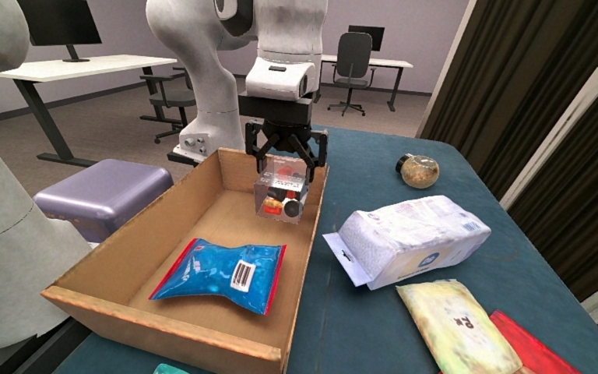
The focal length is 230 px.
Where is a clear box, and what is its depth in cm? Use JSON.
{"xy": [284, 188], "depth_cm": 37.8}
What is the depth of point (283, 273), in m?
0.387
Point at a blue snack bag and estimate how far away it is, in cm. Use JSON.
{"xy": [237, 273], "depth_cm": 31.6}
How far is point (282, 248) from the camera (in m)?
0.382
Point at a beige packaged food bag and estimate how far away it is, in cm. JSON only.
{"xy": [461, 345], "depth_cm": 28.4}
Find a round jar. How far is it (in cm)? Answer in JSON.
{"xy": [422, 176], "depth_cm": 60.1}
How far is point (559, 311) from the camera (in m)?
0.362
